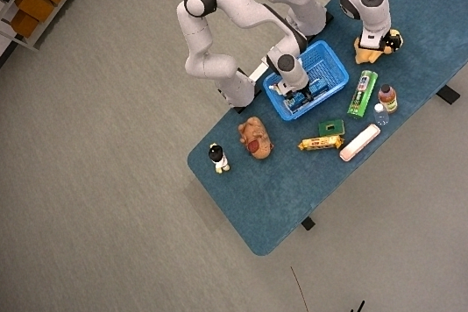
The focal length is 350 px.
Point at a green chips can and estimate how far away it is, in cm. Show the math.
Location: (362, 101)
Edge pixels: (353, 118), (370, 71)
Size in the image = sqrt((370 - 353)^2 + (118 - 71)^2) = 50 px
Physical size: about 21.1 cm
Distance = focal length * physical size / size in the image = 350 * 21.1 / 50 = 147.7 cm
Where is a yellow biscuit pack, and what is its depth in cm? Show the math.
Location: (316, 144)
Edge pixels: (298, 146), (343, 140)
Size in the image = sqrt((343 - 298)^2 + (146 - 140)^2) = 45 px
Physical size: about 19.9 cm
Distance = focal length * physical size / size in the image = 350 * 19.9 / 45 = 154.8 cm
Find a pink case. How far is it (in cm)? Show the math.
Location: (346, 151)
Edge pixels: (341, 158), (376, 126)
Size in the image = sqrt((376 - 341)^2 + (158 - 126)^2) = 47 px
Physical size: about 19.9 cm
Distance = focal length * physical size / size in the image = 350 * 19.9 / 47 = 148.2 cm
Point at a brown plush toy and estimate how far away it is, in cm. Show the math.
Location: (258, 149)
Edge pixels: (244, 123), (268, 155)
Size in the image = sqrt((268 - 244)^2 + (155 - 123)^2) = 40 px
Physical size: about 20.4 cm
Distance = focal length * physical size / size in the image = 350 * 20.4 / 40 = 178.5 cm
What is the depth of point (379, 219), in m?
2.121
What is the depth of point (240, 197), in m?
1.750
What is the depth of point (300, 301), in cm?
223.2
